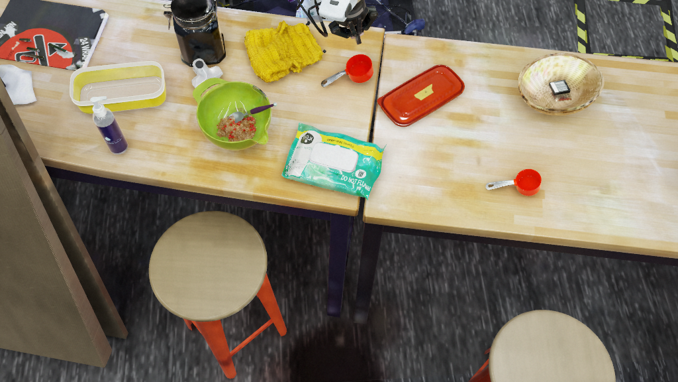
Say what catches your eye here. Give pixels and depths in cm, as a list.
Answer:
- wicker basket [592,83]: 168.7 cm
- red lid [431,86]: 172.9 cm
- black jar [205,31]: 165.4 cm
- stool [194,265]: 181.0 cm
- green bowl [235,93]: 166.1 cm

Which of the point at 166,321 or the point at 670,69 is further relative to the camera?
the point at 166,321

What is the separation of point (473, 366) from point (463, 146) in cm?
104.9

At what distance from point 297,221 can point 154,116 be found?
3.430ft

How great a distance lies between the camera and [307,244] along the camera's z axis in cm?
257.2

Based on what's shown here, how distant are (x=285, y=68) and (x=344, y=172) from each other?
36.6 centimetres

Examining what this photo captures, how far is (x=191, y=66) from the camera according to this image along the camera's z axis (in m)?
1.755

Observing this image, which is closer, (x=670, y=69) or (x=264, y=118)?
(x=264, y=118)

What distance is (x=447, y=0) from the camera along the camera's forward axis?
322.1 cm

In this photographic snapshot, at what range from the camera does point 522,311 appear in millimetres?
2453

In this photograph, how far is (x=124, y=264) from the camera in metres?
2.518

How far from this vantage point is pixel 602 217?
61.59 inches

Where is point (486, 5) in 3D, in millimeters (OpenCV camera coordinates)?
(752, -941, 3208)

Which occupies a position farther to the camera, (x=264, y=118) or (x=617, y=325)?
(x=617, y=325)

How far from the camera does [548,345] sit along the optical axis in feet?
5.674

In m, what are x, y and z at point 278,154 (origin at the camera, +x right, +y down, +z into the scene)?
(-0.157, -0.095, 1.635)

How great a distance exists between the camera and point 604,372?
5.567ft

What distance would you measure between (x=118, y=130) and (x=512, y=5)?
7.625 feet
